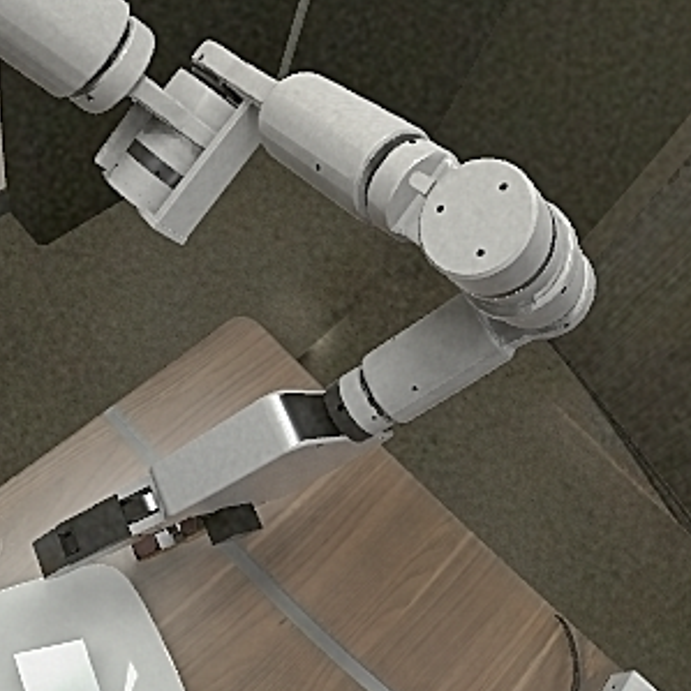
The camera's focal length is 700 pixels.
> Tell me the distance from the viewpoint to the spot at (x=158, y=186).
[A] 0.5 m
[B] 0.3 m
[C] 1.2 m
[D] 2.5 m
[A]
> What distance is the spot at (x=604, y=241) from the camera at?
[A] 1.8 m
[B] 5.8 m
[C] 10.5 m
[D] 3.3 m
[A]
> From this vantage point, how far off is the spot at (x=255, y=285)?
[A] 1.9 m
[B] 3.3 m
[A]
